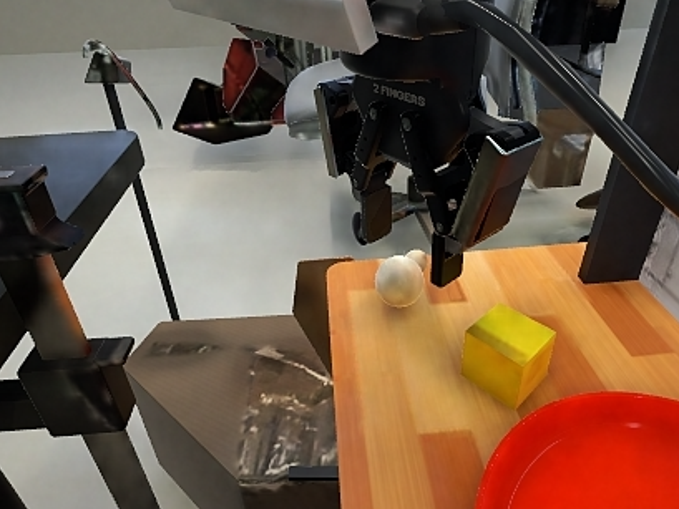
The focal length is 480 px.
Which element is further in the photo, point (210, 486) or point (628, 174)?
point (210, 486)

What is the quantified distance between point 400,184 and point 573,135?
2.003ft

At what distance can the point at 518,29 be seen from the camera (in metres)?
0.097

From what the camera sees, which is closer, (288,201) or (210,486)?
(210,486)

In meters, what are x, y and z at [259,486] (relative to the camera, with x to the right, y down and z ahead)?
(-0.091, 0.271, 0.600)

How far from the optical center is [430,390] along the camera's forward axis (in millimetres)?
301

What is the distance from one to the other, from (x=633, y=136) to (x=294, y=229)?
1.449 metres

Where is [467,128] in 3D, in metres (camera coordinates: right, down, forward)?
(0.061, -0.060, 0.219)

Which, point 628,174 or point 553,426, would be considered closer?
point 553,426

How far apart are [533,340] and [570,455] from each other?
0.060 meters

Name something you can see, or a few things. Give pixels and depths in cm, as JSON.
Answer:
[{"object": "yellow block", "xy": [498, 337], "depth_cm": 28.2}]

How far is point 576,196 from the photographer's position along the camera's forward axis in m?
1.611

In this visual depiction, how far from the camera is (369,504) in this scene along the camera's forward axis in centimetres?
24.8

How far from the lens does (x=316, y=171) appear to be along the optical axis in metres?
1.877

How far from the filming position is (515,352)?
272mm

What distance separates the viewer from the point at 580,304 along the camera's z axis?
1.168 ft

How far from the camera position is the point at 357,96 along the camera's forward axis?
0.874 feet

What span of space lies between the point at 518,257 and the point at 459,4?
333 mm
